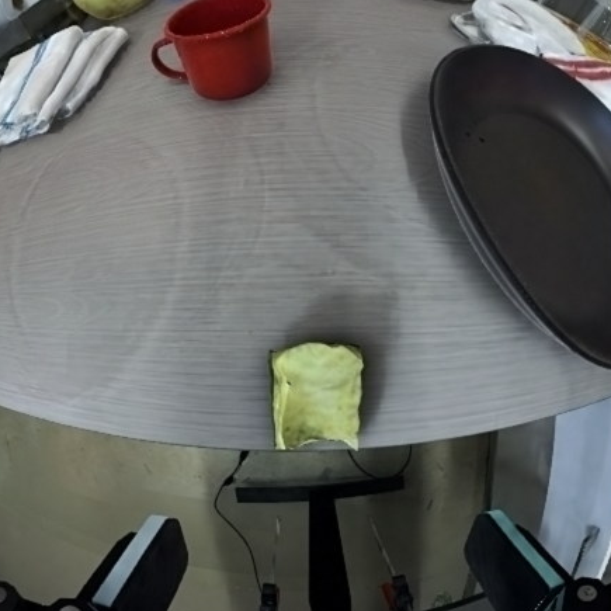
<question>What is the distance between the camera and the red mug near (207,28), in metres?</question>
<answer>0.199</answer>
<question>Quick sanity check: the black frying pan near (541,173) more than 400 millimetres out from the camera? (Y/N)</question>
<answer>N</answer>
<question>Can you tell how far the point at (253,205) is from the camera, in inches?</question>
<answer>8.4</answer>
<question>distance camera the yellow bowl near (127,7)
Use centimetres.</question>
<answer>26.2</answer>
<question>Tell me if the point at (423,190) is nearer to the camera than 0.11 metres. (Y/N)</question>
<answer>N</answer>
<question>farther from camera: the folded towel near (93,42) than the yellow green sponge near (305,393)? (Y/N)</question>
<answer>Y</answer>
